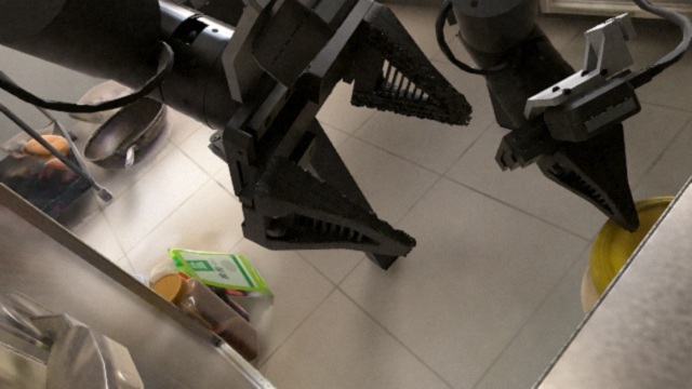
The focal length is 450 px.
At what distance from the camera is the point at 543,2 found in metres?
0.908

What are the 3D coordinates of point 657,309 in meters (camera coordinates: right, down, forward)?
(0.137, 0.051, 0.200)

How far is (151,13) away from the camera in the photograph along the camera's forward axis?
8.44 inches

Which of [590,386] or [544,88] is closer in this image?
[590,386]

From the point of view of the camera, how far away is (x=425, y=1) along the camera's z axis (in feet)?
4.482

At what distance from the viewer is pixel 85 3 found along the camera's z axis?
0.572 feet

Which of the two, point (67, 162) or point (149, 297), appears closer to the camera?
point (149, 297)

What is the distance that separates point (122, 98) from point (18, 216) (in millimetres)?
355

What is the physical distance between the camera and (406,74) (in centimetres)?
26.1

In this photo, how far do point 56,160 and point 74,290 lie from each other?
4.367 ft

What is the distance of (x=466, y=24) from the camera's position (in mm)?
313

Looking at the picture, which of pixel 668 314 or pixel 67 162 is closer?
pixel 668 314

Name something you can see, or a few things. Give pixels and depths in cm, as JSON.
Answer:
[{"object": "green white packet", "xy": [241, 277], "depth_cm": 87.0}]

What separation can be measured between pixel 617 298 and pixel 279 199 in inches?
6.36

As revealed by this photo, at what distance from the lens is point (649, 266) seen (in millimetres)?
213

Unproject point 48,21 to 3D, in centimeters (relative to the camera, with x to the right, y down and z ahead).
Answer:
(-11.0, -6.4, 16.7)

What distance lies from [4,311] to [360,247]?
0.478 feet

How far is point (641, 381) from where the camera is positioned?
185 mm
